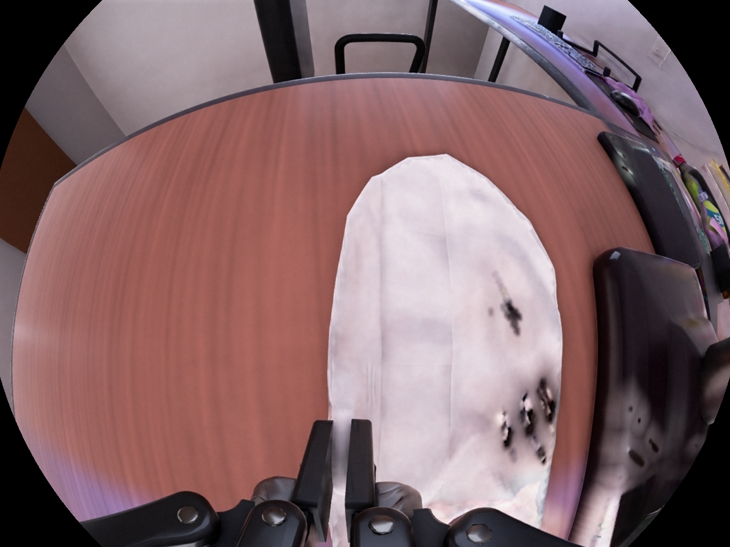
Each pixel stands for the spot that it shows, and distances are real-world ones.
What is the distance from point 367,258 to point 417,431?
0.343ft

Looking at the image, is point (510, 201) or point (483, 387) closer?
point (483, 387)

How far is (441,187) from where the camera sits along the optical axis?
20.1 centimetres

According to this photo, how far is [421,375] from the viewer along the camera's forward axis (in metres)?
0.14

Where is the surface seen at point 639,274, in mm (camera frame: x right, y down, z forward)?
(240, 1, 137)

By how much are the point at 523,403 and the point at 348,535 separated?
0.15 metres

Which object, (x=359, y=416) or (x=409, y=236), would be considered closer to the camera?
(x=359, y=416)

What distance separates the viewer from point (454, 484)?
12.4 cm

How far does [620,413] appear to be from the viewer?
10.9cm

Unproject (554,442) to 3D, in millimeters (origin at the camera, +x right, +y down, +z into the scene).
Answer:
(143, 127, 131)

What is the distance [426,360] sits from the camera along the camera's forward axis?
0.15 metres

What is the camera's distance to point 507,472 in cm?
12.5

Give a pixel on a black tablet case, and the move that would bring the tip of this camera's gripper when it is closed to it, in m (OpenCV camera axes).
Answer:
(635,157), offset (0.446, -0.247, 0.148)

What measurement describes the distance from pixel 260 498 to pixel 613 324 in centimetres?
25.1

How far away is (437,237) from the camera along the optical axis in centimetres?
18.2

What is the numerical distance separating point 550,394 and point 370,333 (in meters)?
0.14

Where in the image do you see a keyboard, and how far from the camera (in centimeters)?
(518,20), 52.2 centimeters

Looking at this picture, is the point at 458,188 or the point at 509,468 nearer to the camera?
the point at 509,468

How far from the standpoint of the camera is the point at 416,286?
0.534 feet
